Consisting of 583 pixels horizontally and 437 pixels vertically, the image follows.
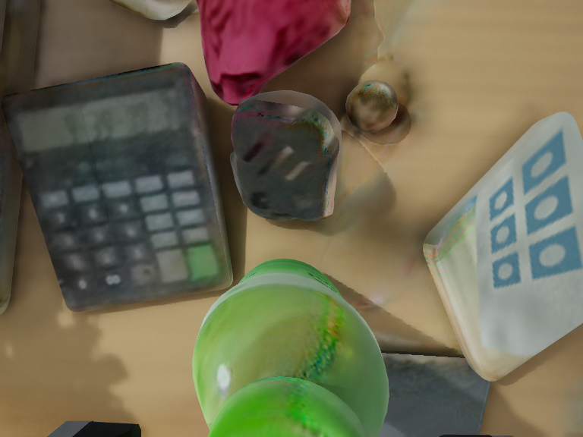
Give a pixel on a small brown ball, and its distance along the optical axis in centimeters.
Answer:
(381, 101), 25.5 centimeters

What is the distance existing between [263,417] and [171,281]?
8.39 inches

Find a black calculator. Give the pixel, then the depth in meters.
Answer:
(138, 213), 0.254 meters

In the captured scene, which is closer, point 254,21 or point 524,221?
point 254,21

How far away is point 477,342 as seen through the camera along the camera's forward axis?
242 mm

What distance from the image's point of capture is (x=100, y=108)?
23.9cm

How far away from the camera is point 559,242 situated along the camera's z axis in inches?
9.50

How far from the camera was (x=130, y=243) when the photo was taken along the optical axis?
0.849ft

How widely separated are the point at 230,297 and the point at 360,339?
46 millimetres

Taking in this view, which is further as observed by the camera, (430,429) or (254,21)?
(430,429)

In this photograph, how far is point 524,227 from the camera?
242 mm

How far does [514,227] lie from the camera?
0.243 metres

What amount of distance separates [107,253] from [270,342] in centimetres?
19.9

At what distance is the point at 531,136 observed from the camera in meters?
0.254

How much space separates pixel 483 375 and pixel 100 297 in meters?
0.265

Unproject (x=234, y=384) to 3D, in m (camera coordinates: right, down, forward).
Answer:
(-0.014, 0.042, 0.095)

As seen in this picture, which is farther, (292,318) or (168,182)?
(168,182)

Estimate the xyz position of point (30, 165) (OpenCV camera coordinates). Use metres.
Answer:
(-0.171, -0.035, 0.246)

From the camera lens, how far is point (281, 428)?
0.216 feet
